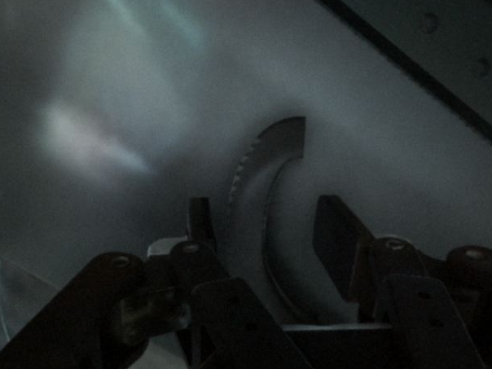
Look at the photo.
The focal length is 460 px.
Input: up or down, tool frame, gripper line to the spot at (120,145), how far
(Unit: millimetres)
Output: up by 22
Input: Tell me how much farther the gripper must advance to line up with the spot at (120,145). (Unit: millimetres) Just the number.
Output: 19
Input: Which way is the spot at (120,145) from the gripper, left or right?
Output: left
Input: sideways + vertical offset from gripper axis to the spot at (452,21)
(Unit: millimetres)
Output: right by 65; up by 64
Input: What is the remaining forward travel for the fingers to reach the spot at (452,21) in millimetres? Just the number.
Output: 20
